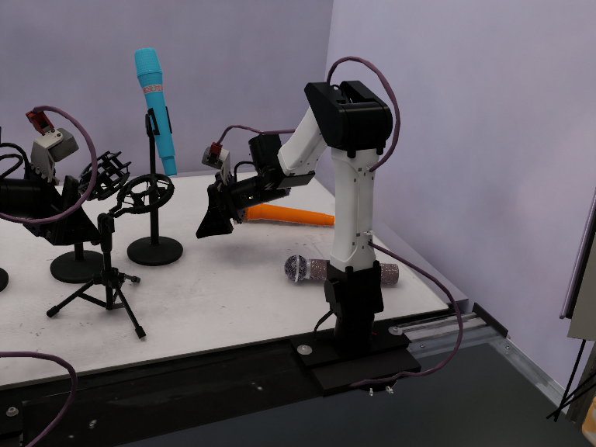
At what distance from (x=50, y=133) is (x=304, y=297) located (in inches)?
21.86

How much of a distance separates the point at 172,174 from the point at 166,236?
265mm

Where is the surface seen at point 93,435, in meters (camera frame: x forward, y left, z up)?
(0.828, 0.281, -0.292)

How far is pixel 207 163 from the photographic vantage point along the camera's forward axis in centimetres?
118.4

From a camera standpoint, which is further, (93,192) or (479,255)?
(479,255)

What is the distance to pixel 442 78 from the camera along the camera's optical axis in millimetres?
1233

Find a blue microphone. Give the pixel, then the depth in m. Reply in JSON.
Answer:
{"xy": [151, 77], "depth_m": 1.084}

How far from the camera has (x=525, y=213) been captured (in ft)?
3.491

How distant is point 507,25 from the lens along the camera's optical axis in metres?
1.055

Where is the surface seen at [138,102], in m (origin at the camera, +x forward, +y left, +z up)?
(1.525, 0.404, 0.306)

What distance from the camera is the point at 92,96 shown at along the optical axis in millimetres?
1473

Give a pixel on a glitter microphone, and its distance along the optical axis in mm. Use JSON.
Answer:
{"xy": [297, 271], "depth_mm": 1188}

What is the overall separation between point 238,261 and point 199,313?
202mm

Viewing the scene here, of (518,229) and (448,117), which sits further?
(448,117)

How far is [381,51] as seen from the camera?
1.428 metres

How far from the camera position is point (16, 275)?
115.0 centimetres

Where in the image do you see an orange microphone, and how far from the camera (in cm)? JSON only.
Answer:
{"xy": [257, 209], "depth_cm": 141.1}

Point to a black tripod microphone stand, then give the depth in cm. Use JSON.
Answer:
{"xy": [105, 223], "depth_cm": 98.3}

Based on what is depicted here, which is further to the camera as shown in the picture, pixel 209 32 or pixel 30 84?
pixel 209 32

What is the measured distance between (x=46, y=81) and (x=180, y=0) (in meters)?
0.370

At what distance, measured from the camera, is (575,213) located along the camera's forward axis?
3.172ft
